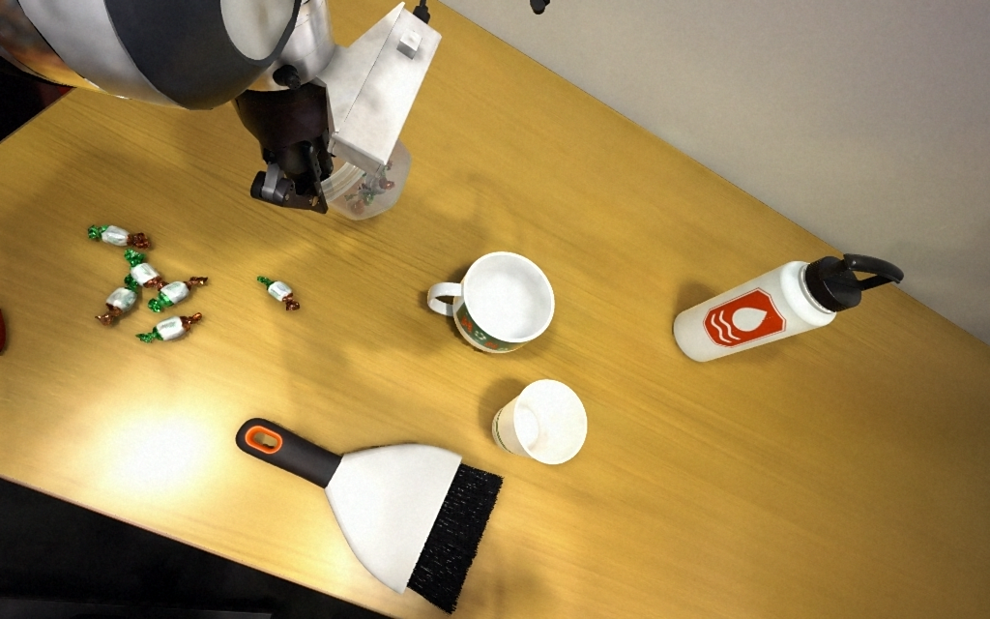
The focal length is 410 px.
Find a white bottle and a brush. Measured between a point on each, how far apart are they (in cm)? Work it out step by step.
White bottle: pixel (727, 332), depth ~ 59.7 cm
Brush: pixel (415, 488), depth ~ 45.5 cm
Difference in the image plane ~ 45.5 cm
Depth difference = 59.7 - 45.5 = 14.2 cm
Total distance = sqrt(difference in the image plane**2 + depth difference**2) = sqrt(45.5**2 + 14.2**2) = 47.7 cm
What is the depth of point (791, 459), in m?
0.68
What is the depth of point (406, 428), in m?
0.50
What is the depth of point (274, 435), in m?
0.43
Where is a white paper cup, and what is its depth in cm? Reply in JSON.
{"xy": [536, 424], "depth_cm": 54.6}
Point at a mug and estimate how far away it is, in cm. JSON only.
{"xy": [497, 302], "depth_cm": 58.9}
